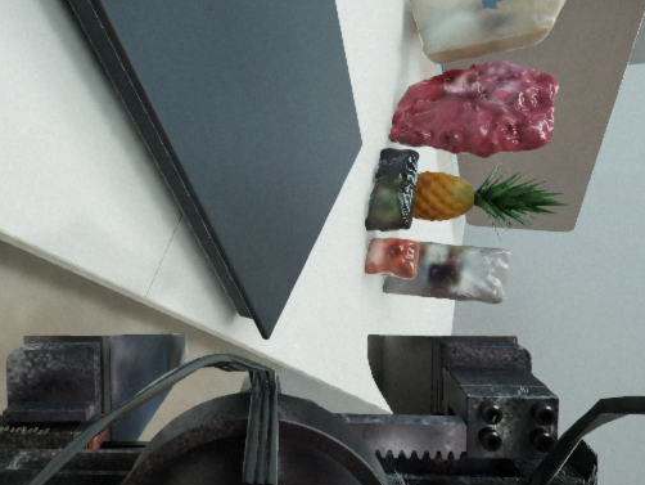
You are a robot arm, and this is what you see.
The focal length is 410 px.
- i need the depth for the pineapple at 441,201
I need it in cm.
= 59.8
- What's the range from the camera to the grey packet at 472,275? I need it in cm.
= 60.4
- Of the two, the point at 117,138 and the bumpy red block at 491,113, which one is farther back?
= bumpy red block at 491,113
- For this image, determine the depth of the dark snack bag at 392,167. I need it in cm.
= 55.6
- Depth estimate for the point at 228,27, please. I need it in cm.
= 21.1
- Need depth of the point at 465,1 from the camera. I need it in cm.
= 58.7
